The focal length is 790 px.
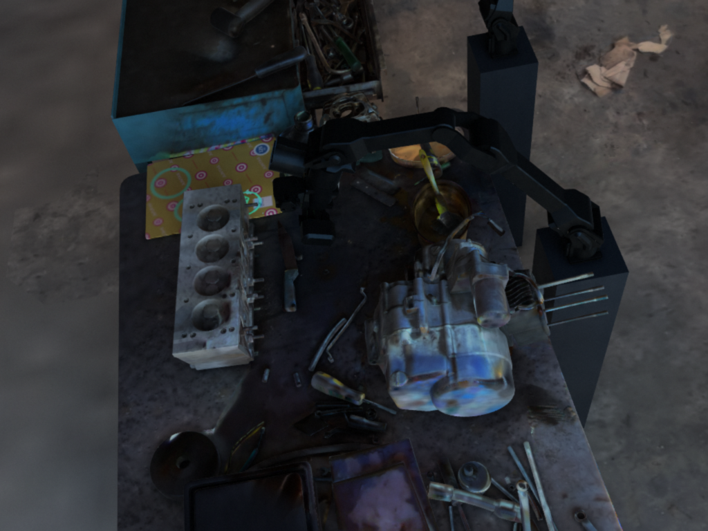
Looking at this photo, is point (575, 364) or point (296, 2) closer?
point (575, 364)

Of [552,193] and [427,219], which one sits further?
[427,219]

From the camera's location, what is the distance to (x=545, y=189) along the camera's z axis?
1388 millimetres

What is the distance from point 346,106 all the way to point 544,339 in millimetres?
698

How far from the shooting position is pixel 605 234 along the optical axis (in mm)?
1570

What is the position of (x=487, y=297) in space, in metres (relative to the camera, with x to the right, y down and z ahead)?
(0.208, 0.050, 1.235)

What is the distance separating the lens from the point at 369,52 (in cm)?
193.7

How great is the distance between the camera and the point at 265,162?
1.78m

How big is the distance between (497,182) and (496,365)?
1038 millimetres

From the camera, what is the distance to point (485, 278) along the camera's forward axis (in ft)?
4.12

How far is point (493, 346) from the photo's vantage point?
50.35 inches

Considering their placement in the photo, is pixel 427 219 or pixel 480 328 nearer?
pixel 480 328

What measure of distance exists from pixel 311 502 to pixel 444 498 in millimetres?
213

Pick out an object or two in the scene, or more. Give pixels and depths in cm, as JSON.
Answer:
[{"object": "dark round disc", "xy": [183, 452], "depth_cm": 137.9}, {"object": "mallet", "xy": [218, 20], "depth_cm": 184.6}, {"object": "knife", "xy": [288, 295], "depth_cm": 155.5}, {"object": "flat metal strip", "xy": [364, 188], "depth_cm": 170.4}, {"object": "bulky engine component", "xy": [433, 339], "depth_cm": 129.0}]

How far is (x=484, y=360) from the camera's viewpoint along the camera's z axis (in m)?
1.26

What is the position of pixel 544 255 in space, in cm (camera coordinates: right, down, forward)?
(37.9, -2.0, 157.3)

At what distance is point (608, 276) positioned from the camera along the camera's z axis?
59.75 inches

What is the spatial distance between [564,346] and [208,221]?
0.81 m
